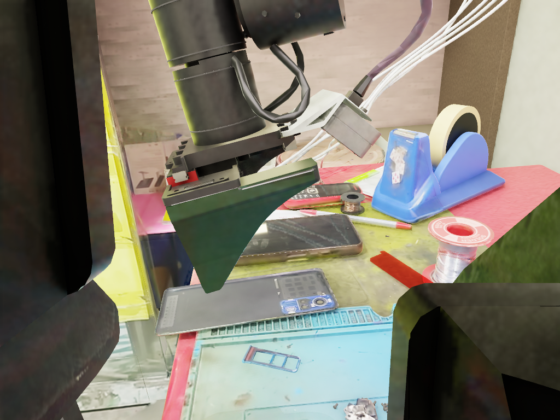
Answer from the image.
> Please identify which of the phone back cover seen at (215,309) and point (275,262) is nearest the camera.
The phone back cover seen at (215,309).
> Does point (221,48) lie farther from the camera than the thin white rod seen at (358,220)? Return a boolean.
False
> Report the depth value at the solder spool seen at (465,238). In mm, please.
341 millimetres.
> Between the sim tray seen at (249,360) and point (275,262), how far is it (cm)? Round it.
13 centimetres.
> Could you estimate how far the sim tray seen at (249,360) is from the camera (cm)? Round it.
30 centimetres.
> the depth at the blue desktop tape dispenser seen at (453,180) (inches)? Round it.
21 inches.
